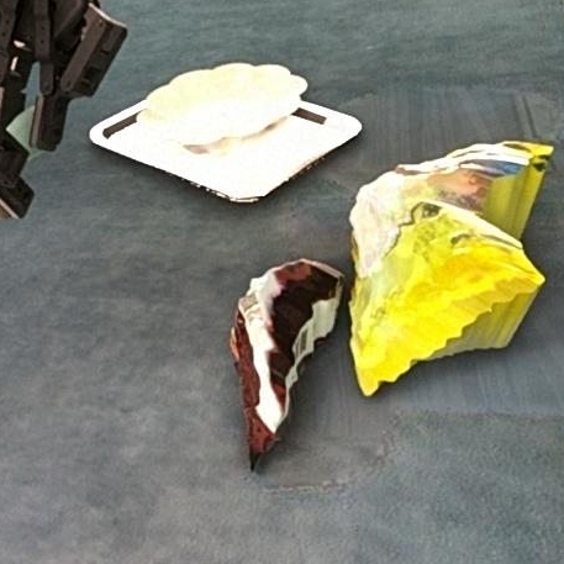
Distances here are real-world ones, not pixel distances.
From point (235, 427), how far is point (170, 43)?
69.7 centimetres

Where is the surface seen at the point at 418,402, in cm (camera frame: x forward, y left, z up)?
(60.7, -9.6, -8.5)

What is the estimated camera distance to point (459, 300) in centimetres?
59.4

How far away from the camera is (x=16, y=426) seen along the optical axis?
0.636 metres

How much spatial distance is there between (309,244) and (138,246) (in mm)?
153

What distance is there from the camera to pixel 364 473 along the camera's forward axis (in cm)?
56.3

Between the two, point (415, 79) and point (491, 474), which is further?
point (415, 79)

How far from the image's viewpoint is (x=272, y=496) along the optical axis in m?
0.557

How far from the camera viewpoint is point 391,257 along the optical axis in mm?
655

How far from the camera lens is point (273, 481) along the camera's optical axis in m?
0.566

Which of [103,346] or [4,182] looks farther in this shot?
[103,346]

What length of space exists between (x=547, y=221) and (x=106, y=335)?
38.8cm

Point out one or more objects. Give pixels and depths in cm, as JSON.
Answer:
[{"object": "yellow snack bag", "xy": [426, 254], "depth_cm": 62.8}, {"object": "scalloped plate", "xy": [203, 94], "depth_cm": 100.8}, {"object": "brown white snack bag", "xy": [265, 341], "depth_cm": 61.0}]

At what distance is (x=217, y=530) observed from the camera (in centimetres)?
54.1

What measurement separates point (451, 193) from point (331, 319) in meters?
0.131

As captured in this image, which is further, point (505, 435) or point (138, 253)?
point (138, 253)

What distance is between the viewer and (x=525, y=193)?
72.6cm

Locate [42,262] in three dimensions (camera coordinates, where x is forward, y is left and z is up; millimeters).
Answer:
(799, 210, 16)
